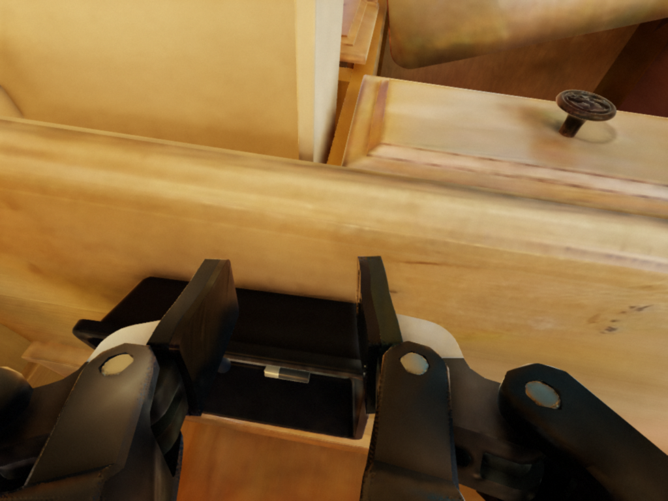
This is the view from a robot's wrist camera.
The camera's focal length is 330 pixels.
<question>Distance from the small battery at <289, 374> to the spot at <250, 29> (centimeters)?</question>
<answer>28.8 centimeters.</answer>
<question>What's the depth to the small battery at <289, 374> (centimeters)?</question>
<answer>31.1 centimeters.</answer>
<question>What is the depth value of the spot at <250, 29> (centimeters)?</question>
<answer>25.0 centimeters.</answer>
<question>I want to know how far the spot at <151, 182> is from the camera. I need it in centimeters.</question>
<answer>16.1 centimeters.</answer>
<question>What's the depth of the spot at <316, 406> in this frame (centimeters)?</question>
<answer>30.9 centimeters.</answer>
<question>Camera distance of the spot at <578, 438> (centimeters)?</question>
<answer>4.6 centimeters.</answer>
